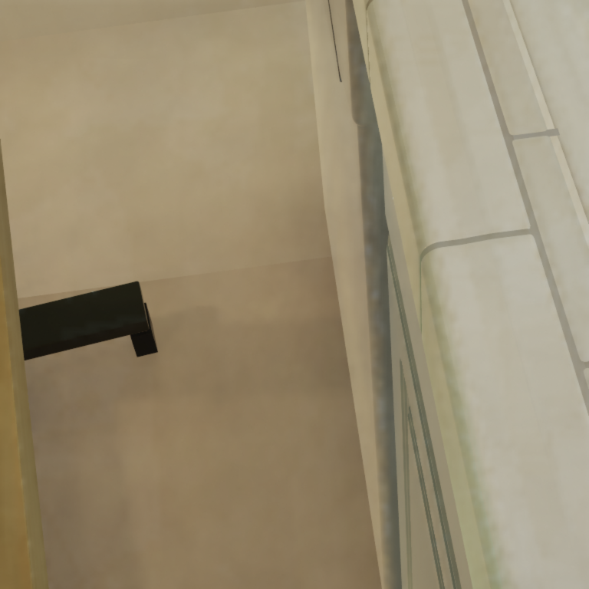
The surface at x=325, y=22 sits 92.3 cm from the camera.
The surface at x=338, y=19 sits 69.7 cm from the camera.
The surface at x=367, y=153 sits 70.9 cm from the camera.
